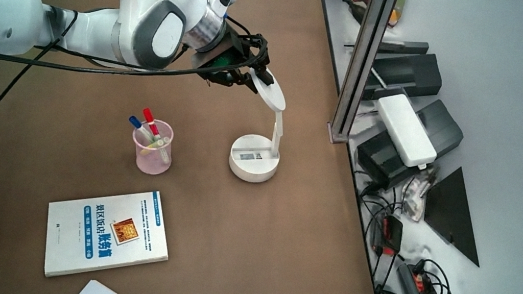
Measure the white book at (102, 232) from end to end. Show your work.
True size ≈ 23.7 cm
Edges: (46, 240), (163, 224)
Apparent size = √((163 − 46)² + (240 − 224)²) = 118 px
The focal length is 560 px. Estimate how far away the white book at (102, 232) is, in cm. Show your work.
Distance = focal length × true size / apparent size = 560 × 23.7 / 118 = 112.5 cm
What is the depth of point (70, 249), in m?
1.131
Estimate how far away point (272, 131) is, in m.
1.427
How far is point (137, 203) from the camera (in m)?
1.223
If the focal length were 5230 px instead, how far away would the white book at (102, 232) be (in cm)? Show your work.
Distance = focal length × true size / apparent size = 5230 × 23.7 / 118 = 1050.4 cm
